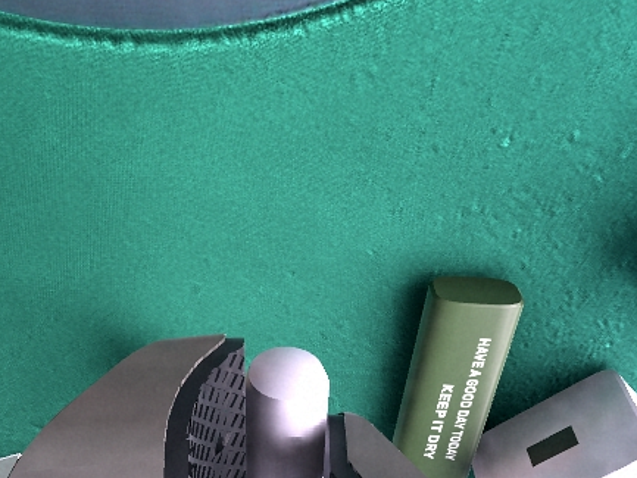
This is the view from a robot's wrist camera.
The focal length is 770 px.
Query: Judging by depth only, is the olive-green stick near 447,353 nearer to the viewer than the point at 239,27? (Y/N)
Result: N
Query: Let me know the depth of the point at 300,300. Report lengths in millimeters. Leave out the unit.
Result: 199
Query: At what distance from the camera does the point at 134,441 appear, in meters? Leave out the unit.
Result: 0.080
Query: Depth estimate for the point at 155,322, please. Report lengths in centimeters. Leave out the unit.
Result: 20.1
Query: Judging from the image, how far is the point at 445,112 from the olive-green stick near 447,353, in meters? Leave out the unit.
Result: 0.062
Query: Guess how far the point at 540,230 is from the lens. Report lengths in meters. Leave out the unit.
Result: 0.191
